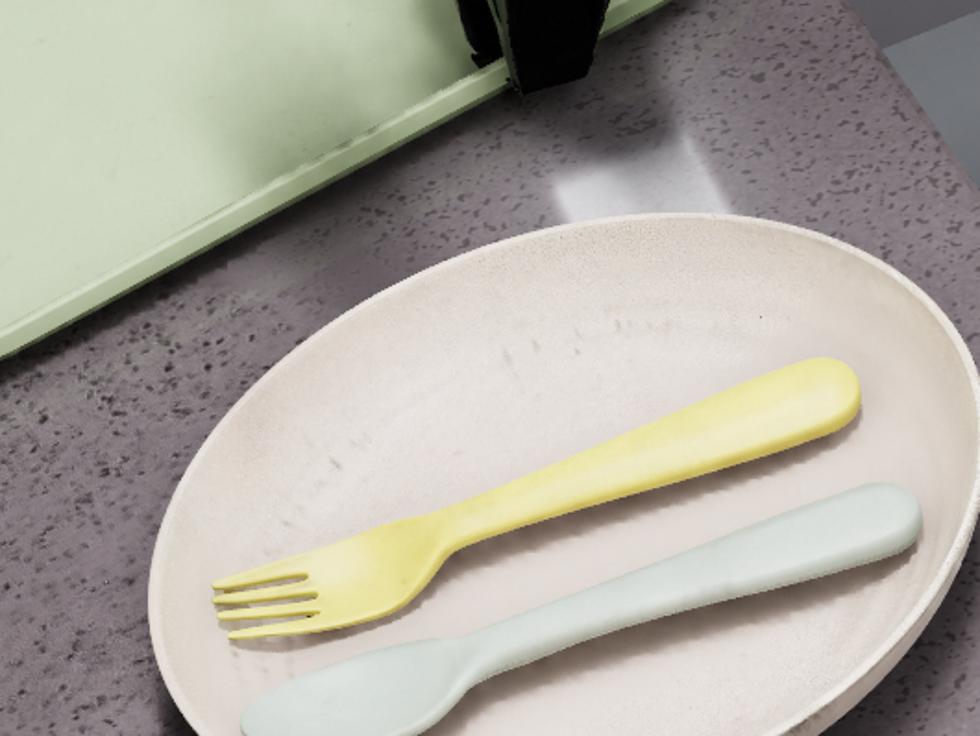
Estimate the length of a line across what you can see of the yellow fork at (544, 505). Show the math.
True size ≈ 15.2 cm
Opposite edges: (239, 621), (859, 387)
Apparent size = √((859 − 239)² + (621 − 387)²) = 663 px
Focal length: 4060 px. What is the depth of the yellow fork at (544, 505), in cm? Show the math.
Distance from the camera = focal length × true size / apparent size = 4060 × 15.2 / 663 = 93.1 cm
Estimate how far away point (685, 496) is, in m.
0.94
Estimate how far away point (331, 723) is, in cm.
90.3
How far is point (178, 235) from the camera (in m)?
1.04
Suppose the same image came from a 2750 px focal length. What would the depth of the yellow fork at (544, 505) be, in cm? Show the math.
Distance from the camera = focal length × true size / apparent size = 2750 × 15.2 / 663 = 63.0 cm
